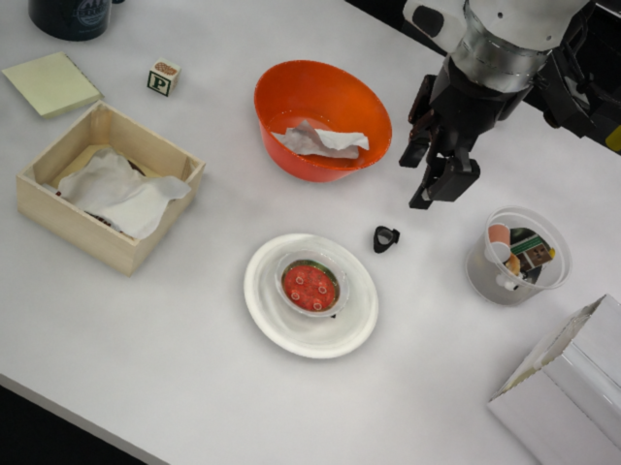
Which is at less depth: the white crumpled tissue at [334, 147] or the white crumpled sheet at [120, 194]? -> The white crumpled sheet.
Depth to the small container at [297, 271], please. Report lengths in centimetres. Say it as you would aloud. -> Seventy-three centimetres.
please estimate depth for the clear plastic tub at [481, 274]
Report lengths in centimetres. Say it as you would aloud. -> Seventy-nine centimetres.
What distance is the point at [142, 263] from the camera at, in centimetres? Say it as you would aloud. -> Sixty-nine centimetres.
Which is closer: the point at [39, 76], the point at [340, 14]? -> The point at [39, 76].
Give the depth of the point at [419, 306] relative to the camera. Report lengths in centimetres. Say it as you would aloud. -> Seventy-seven centimetres.
i need the depth for the point at [214, 324]
Report lengths in centimetres. Say it as you would aloud. -> Sixty-eight centimetres.
What's the range from the camera to the point at [555, 435], in centimetres? Say it as you would aloud. -> Sixty-seven centimetres.
